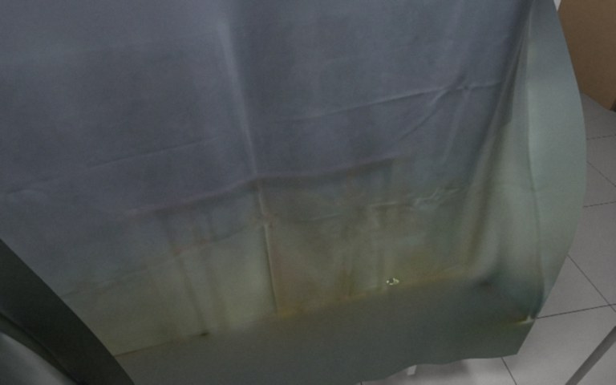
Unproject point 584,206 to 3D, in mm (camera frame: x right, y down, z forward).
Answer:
(1586, 81, 2315)

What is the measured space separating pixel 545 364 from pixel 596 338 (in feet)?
0.926

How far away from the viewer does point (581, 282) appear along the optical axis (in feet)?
6.348

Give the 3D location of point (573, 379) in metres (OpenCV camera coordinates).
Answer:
(0.803, 0.567, 1.221)

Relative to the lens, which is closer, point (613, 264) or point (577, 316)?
point (577, 316)

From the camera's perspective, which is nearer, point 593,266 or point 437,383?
point 437,383

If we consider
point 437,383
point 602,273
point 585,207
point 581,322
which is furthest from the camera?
point 585,207

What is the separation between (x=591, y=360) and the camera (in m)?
1.135

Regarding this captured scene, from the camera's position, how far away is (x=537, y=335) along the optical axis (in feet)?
5.727

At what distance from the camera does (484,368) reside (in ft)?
5.416

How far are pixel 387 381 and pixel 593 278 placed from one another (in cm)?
115.5

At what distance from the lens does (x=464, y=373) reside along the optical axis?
5.381 feet

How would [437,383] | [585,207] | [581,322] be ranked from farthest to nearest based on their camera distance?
[585,207] → [581,322] → [437,383]

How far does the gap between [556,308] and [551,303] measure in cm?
2.8

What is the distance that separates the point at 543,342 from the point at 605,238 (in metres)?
0.804

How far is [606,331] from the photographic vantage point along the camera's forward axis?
68.68 inches

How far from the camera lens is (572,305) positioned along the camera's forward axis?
1848mm

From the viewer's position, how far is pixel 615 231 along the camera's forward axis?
2.165 m

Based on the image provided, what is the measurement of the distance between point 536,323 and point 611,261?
1.998 feet

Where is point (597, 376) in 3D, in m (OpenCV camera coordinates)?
(1.155, 0.733, 1.606)

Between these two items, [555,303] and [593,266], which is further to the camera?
[593,266]

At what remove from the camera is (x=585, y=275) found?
77.39 inches

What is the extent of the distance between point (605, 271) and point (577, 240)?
20.9 centimetres
